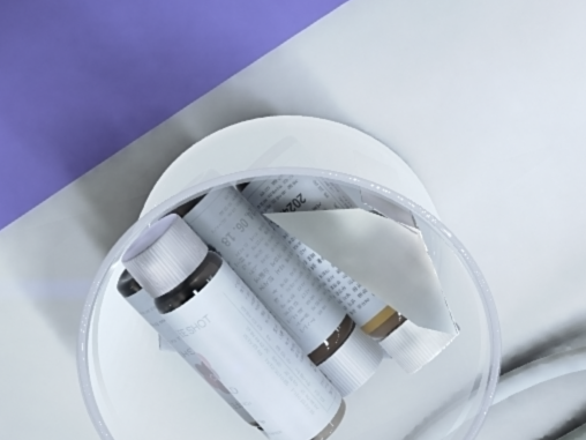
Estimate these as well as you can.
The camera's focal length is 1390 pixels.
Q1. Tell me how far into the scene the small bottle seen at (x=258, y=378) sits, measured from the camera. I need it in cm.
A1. 39.4 cm

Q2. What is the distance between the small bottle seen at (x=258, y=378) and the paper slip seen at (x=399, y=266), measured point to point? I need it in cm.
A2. 5.1 cm

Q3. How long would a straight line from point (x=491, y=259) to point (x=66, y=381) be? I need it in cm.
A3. 14.9 cm

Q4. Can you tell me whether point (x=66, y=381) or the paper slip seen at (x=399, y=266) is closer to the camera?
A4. The paper slip seen at (x=399, y=266)

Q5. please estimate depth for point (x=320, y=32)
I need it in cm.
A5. 42.5 cm

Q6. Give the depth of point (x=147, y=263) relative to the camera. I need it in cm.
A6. 38.4 cm

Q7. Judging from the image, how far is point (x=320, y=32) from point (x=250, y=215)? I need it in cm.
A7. 6.2 cm

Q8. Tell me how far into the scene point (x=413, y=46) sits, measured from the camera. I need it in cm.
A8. 42.7 cm

